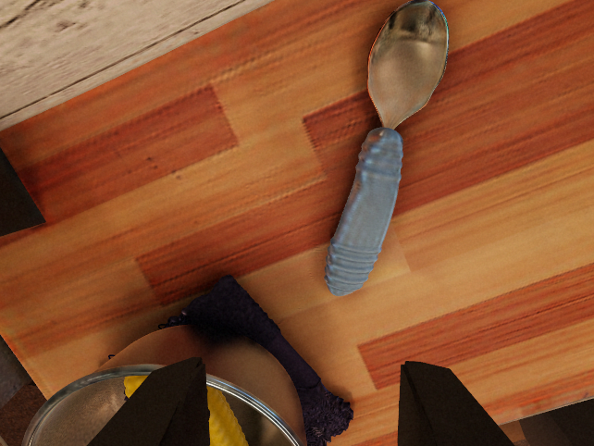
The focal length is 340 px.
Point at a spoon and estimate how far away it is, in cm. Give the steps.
Pixel: (353, 248)
Edge pixels: (327, 285), (428, 1)
Size in the image = √((428 − 327)² + (285 − 1)²) = 301 px
Physical size ≈ 12.5 cm
Depth = focal length × physical size ÷ size in the image = 340 × 12.5 ÷ 301 = 14.1 cm
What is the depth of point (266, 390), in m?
0.133
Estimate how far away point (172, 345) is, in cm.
13.7
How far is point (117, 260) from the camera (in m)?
0.166
